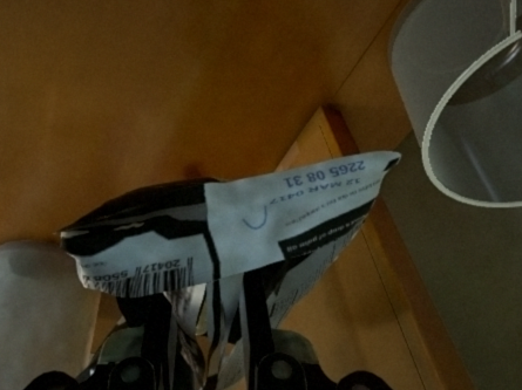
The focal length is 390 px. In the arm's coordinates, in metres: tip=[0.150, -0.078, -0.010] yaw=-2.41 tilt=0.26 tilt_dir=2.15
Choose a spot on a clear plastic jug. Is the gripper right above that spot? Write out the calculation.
Clear plastic jug: at (476, 124)
Going straight down, the gripper lands at: (210, 249)
Gap right in the picture ≈ 0.195 m
Gap up in the picture ≈ -0.045 m, ignoring height (the point only appears above the landing spot because of the viewpoint)
Picture right, in the arm's axes = (cos(yaw), sin(yaw)) = (cos(-2.41), sin(-2.41)) = (-0.744, -0.668)
Picture up, in the arm's axes = (-sin(yaw), cos(yaw)) = (0.668, -0.744)
Move = gap right × picture right + gap up × picture up = 0.195 × (-0.744, -0.668) + (-0.045) × (0.668, -0.744) = (-0.175, -0.097) m
Goal = tip + move = (0.150, -0.078) + (-0.175, -0.097) = (-0.025, -0.175) m
Length of the move = √((-0.175)² + (-0.097)²) = 0.200 m
Lined up (within 0.02 m)? 0.200 ≥ 0.02, so no
